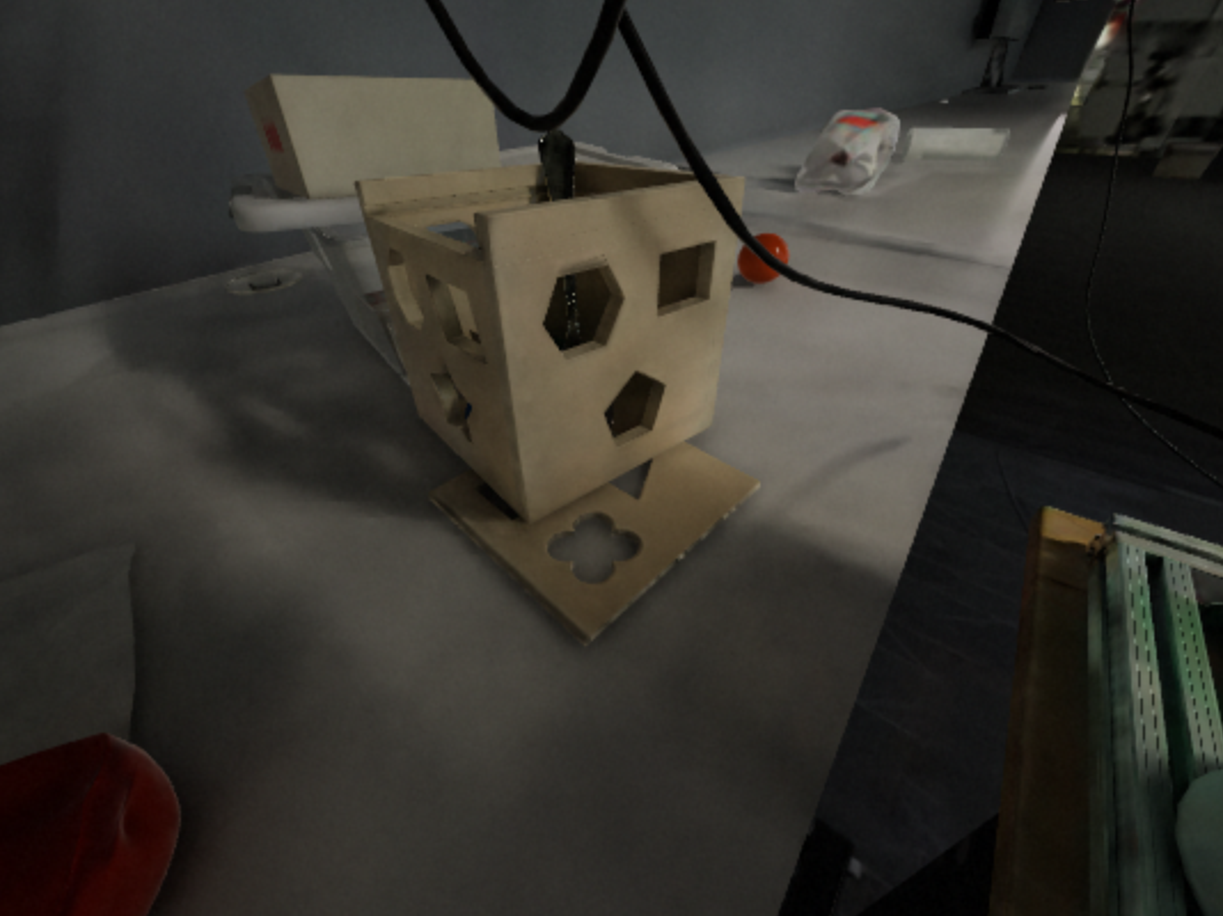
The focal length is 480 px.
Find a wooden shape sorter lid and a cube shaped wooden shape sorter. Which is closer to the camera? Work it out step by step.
Wooden shape sorter lid: at (683, 507), depth: about 25.4 cm
Cube shaped wooden shape sorter: at (642, 243), depth: about 20.7 cm
Compare the depths: 20.7 < 25.4
Closer to the camera: cube shaped wooden shape sorter
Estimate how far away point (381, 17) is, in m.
0.626
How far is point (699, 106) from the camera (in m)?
1.244
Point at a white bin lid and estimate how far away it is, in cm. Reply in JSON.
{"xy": [269, 207], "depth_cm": 28.1}
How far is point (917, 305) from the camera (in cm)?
29.6
